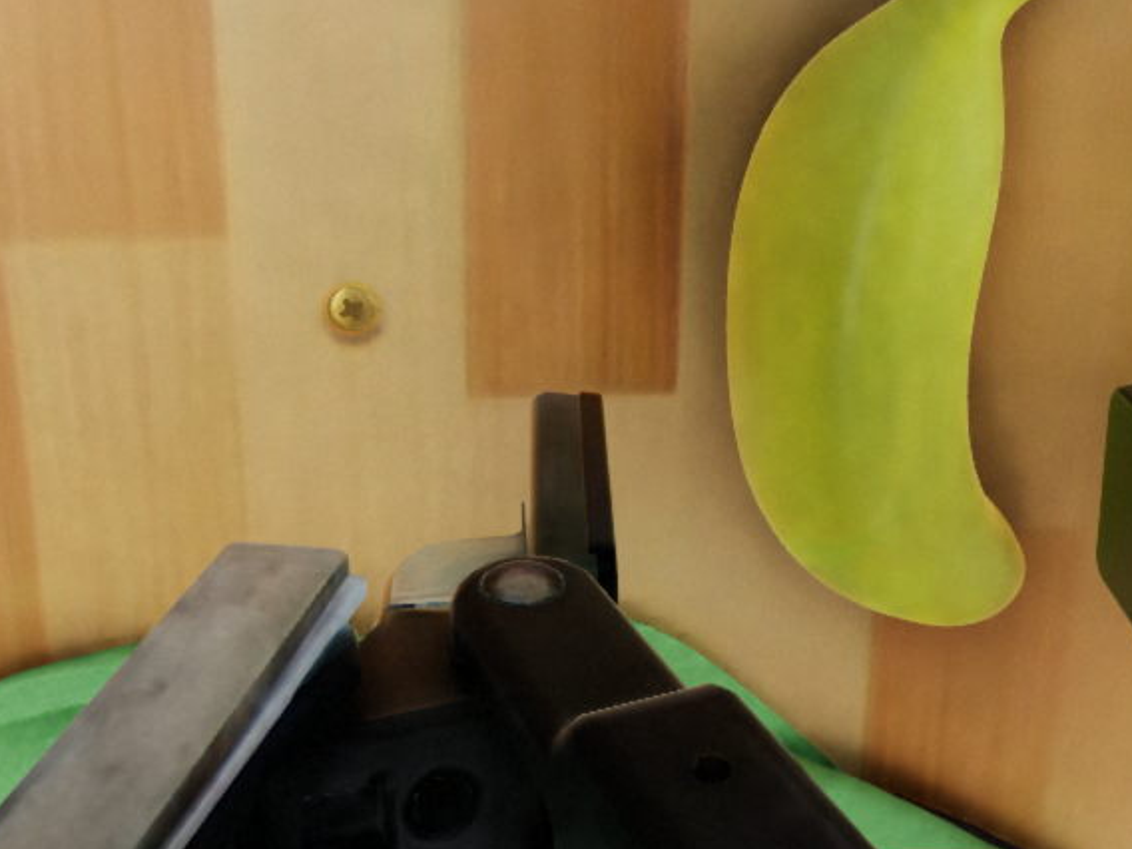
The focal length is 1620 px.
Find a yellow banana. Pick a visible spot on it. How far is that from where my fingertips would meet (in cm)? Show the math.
Where the fingertips would meet: pixel (845, 450), depth ≈ 17.0 cm
Yellow banana: pixel (877, 355), depth ≈ 18.9 cm
Forward = object depth - fingertip depth = 18.9 - 17.0 = 1.9 cm
Right of the fingertips ≈ 0.8 cm
Down from the fingertips ≈ -0.9 cm
Total distance = √(forward² + right² + down²) = √(1.9² + 0.8² + (-0.9)²) = 2.2 cm
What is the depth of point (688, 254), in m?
0.22
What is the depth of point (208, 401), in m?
0.22
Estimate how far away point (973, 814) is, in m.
0.25
